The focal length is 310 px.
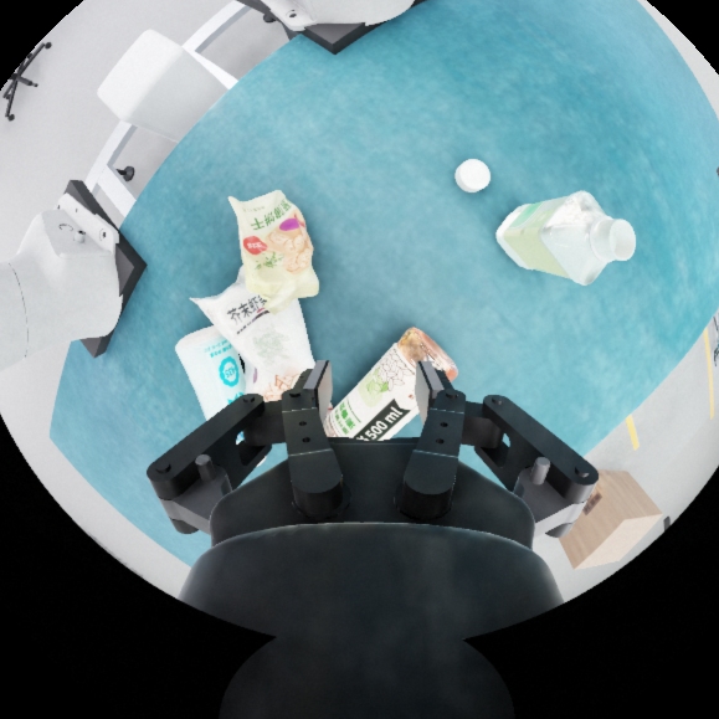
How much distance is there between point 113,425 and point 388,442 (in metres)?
0.544

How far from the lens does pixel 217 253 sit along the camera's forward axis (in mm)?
301

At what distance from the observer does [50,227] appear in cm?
20.7

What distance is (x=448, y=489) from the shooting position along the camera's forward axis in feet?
0.204

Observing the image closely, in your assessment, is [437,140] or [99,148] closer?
[437,140]

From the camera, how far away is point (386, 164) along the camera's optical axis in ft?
0.857

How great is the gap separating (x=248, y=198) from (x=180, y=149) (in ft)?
0.393

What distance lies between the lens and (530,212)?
8.82 inches

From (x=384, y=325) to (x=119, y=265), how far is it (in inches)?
12.98

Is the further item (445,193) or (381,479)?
(445,193)

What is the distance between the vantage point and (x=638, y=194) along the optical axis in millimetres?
238

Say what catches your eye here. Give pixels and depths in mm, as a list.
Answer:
- clear bottle (547, 232): 175 mm
- yellow snack bag (265, 265): 235 mm

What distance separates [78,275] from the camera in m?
0.228

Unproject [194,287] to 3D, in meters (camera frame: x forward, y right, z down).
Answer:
(0.316, -0.193, -0.082)

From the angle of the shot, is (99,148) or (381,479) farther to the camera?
(99,148)

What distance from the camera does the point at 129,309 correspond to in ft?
1.080

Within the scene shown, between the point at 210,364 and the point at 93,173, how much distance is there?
1.216m

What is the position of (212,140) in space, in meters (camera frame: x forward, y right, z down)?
(0.253, -0.166, -0.240)
